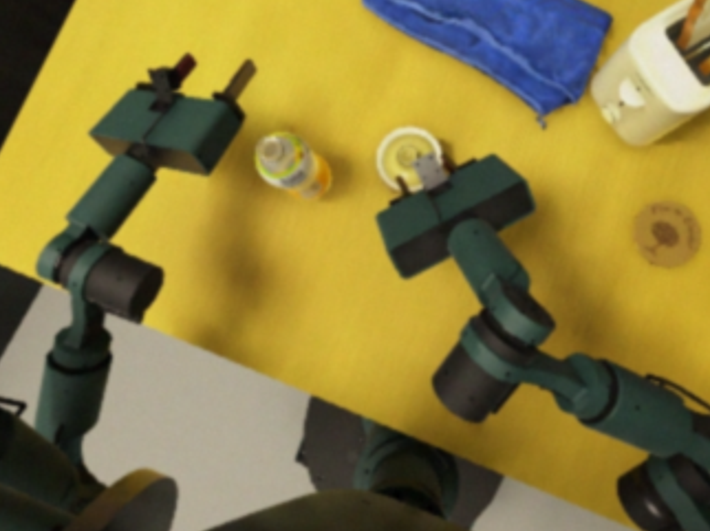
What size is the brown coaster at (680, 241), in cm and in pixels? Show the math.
Physical size ≈ 9.9 cm
Opposite edges: (667, 200), (667, 268)
Apparent size = 268 - 200 = 68 px
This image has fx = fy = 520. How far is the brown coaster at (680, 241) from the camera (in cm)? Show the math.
Depth = focal length · physical size / apparent size = 520 · 9.9 / 68 = 75.7 cm
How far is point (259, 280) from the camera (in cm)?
75.8
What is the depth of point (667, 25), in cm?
62.4
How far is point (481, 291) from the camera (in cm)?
42.4
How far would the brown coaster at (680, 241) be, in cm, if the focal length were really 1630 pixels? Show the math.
Depth = focal length · physical size / apparent size = 1630 · 9.9 / 68 = 237.3 cm
